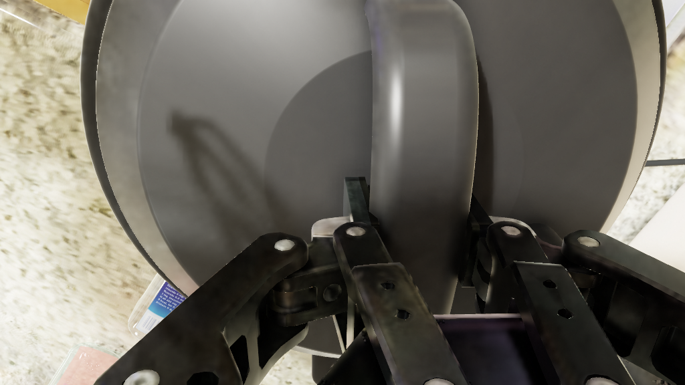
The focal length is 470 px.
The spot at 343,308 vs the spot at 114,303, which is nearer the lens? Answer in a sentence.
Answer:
That would be the spot at 343,308.
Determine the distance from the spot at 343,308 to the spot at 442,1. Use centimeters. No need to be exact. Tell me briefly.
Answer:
10 cm or so.
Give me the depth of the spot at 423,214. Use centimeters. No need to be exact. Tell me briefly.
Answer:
Roughly 13 cm from the viewpoint.
